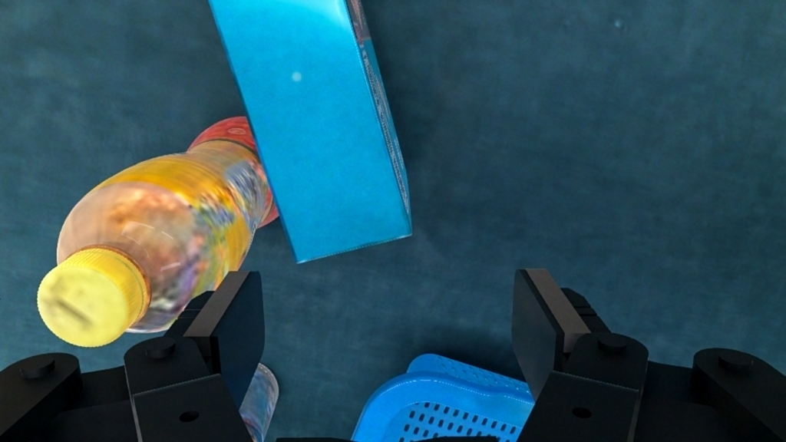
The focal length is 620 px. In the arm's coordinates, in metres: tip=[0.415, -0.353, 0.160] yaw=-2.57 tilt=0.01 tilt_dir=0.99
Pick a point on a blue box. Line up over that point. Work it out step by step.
Blue box: pixel (289, 87)
Going straight down, the gripper lands at: (391, 188)
Error right in the picture ≈ -0.043 m
Error up in the picture ≈ 0.043 m
Picture right, in the arm's axes = (cos(yaw), sin(yaw)) = (cos(-2.57), sin(-2.57)) = (-0.841, -0.541)
Picture up, in the arm's axes = (-sin(yaw), cos(yaw)) = (0.541, -0.841)
Move = error right · picture right + error up · picture up = -0.043 · (-0.841, -0.541) + 0.043 · (0.541, -0.841) = (0.059, -0.013) m
Target = tip + move = (0.415, -0.353) + (0.059, -0.013) = (0.474, -0.366) m
Length of the move = √(0.059² + (-0.013)²) = 0.060 m
Lined up already (within 0.02 m)? 0.060 ≥ 0.02, so no
